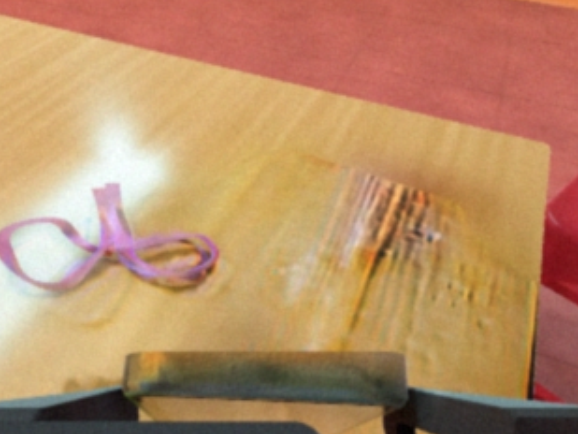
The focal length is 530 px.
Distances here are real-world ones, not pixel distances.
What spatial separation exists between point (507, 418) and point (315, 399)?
52 mm

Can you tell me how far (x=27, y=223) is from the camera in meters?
0.38

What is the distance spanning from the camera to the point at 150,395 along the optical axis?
0.446 ft

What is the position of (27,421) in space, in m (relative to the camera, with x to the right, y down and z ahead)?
(-0.047, 0.036, 0.089)

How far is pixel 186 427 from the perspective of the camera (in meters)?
0.09

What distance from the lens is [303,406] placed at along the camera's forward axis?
0.15m

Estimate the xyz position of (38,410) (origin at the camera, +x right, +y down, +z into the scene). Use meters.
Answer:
(-0.047, 0.036, 0.093)

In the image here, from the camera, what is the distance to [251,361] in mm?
138

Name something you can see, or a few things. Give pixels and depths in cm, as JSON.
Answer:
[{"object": "purple ribbon", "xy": [2, 245], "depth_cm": 35.9}]

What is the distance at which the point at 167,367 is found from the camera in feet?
0.44

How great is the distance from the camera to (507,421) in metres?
0.10

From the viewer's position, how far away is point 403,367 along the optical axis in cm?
14.6
